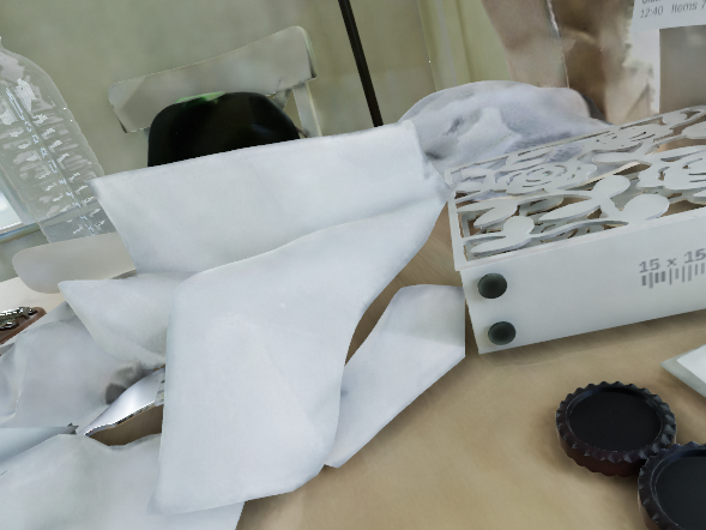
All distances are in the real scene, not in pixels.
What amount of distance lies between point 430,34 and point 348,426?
47.06 inches

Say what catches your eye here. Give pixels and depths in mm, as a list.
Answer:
- white napkin [285,401]: 162 mm

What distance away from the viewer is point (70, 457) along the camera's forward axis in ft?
0.623

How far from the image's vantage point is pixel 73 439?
0.641 feet

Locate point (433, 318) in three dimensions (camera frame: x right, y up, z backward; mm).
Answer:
(36, -23, -204)

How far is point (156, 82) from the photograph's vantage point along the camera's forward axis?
107.2cm

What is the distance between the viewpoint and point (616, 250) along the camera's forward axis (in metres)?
0.159

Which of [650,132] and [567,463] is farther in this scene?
[650,132]

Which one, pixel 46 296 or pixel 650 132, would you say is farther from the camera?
pixel 46 296

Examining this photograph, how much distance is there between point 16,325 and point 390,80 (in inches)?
42.74

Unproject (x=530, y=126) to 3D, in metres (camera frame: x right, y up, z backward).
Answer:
(0.124, 0.094, -0.332)

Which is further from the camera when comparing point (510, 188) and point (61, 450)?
point (510, 188)

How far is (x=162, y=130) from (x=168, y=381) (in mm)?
928

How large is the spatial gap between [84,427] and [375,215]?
0.161 metres

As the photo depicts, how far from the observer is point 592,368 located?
0.530 feet

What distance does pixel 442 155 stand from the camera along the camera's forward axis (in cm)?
36.1

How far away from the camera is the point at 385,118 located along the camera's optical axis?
1.281m

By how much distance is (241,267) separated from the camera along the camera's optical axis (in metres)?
0.178
